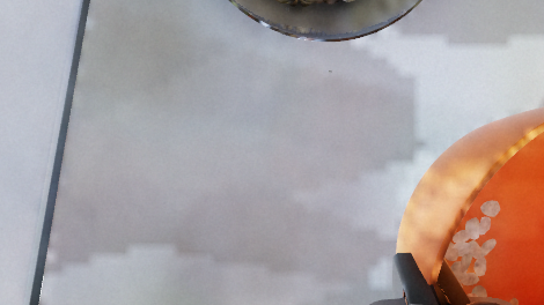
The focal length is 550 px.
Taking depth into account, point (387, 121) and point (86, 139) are 6.3 inches apart.
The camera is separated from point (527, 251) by 8.1 inches.
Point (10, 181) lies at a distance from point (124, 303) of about 3.4 inches.
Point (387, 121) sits 12.1 inches from the camera.
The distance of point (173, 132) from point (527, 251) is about 7.1 inches.
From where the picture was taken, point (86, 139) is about 11.2 inches away.
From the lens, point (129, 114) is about 11.3 inches away.
